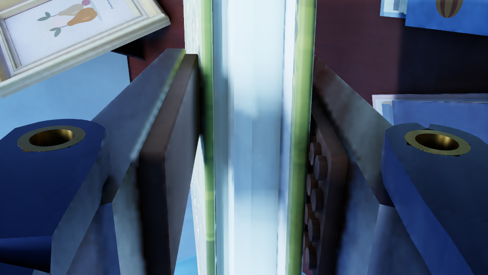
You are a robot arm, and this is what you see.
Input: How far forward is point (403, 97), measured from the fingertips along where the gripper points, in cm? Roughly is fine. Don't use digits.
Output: fifteen centimetres
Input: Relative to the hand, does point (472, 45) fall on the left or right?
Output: right
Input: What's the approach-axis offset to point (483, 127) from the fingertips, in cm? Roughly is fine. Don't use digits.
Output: eight centimetres
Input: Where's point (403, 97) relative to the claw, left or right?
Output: right
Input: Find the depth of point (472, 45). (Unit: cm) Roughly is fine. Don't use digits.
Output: twenty-two centimetres
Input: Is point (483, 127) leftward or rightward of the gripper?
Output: right
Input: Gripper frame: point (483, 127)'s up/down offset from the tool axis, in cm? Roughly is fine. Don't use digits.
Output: down by four centimetres
